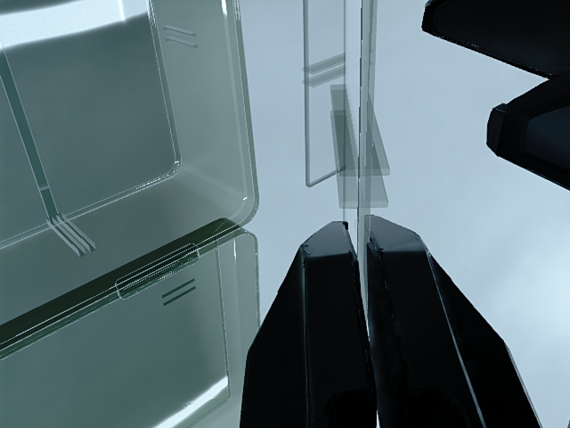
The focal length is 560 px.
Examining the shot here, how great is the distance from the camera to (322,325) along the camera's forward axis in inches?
2.67

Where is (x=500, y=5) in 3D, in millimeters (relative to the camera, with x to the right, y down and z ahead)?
(44, -42, 113)

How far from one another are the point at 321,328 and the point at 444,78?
0.901 ft

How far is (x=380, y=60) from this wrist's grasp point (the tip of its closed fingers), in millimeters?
181

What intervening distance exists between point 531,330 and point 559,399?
0.299m

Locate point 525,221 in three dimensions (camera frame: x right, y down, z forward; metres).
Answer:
(0.204, 0.006, 0.472)

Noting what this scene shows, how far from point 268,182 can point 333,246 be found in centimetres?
16.6

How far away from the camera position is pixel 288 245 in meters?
0.275

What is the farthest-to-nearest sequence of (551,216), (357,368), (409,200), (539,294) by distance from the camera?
(539,294) > (551,216) > (409,200) > (357,368)

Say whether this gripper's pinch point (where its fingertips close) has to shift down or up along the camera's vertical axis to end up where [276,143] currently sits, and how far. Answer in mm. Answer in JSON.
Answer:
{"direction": "up", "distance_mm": 34}

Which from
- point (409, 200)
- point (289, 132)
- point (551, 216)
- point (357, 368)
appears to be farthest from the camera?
point (551, 216)

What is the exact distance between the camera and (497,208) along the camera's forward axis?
423mm

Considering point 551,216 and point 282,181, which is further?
point 551,216

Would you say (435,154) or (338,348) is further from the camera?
(435,154)

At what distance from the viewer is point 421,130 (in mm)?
316

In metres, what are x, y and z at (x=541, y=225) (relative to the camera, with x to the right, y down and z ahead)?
(0.230, 0.010, 0.501)

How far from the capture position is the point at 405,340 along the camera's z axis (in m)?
0.064

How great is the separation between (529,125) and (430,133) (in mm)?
264

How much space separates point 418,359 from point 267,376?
19mm

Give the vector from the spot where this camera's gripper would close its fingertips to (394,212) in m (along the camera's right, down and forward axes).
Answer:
(0.052, -0.004, 0.219)

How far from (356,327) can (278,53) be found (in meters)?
0.178

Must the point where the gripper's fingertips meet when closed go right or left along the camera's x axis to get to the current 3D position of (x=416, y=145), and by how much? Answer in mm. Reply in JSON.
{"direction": "right", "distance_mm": 62}

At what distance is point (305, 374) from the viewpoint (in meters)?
0.067

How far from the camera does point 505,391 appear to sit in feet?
0.212

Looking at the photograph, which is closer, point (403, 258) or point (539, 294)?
point (403, 258)

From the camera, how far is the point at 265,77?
0.744ft

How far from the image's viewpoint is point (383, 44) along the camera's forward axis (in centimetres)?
26.7
